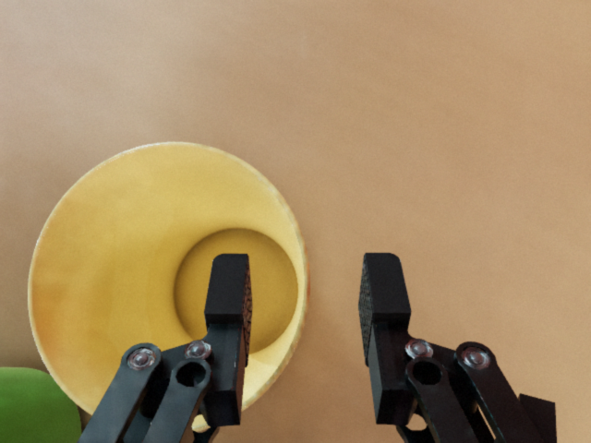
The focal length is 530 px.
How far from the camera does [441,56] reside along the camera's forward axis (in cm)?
22.2

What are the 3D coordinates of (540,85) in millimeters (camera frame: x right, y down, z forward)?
(99, -55, 215)

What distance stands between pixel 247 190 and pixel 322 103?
0.080 metres

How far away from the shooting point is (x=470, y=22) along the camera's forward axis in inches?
8.77

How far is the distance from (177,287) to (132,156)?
0.278 feet

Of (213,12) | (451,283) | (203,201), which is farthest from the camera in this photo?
(213,12)

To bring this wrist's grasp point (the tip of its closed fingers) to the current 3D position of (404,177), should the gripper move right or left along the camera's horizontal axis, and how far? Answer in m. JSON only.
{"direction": "right", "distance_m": 0.042}

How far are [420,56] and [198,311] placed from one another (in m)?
0.139

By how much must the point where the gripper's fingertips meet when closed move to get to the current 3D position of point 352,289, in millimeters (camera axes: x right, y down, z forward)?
(20, 11, 88)

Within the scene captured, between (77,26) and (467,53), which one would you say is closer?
(467,53)

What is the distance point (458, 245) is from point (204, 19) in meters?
0.146

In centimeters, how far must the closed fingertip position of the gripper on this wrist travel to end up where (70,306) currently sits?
7.4

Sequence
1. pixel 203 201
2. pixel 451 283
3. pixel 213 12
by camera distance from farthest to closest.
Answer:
pixel 213 12
pixel 451 283
pixel 203 201

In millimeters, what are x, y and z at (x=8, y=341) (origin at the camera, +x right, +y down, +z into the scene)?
(-121, 50, 225)

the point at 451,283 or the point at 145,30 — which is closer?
the point at 451,283

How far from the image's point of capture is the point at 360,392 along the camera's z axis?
205 mm

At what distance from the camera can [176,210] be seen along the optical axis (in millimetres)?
186

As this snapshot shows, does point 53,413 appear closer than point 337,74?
Yes

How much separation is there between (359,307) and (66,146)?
0.550 feet

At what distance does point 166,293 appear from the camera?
0.692 feet

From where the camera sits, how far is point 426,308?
20.7 cm

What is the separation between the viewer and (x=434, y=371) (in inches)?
3.89

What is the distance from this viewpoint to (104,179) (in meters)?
0.149

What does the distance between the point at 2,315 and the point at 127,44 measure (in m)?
0.130

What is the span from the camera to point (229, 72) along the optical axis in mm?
232

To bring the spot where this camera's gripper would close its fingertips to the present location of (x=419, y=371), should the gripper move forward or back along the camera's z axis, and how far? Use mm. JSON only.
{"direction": "back", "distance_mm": 24}

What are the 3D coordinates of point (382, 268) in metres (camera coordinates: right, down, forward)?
(0.019, 0.010, 0.117)
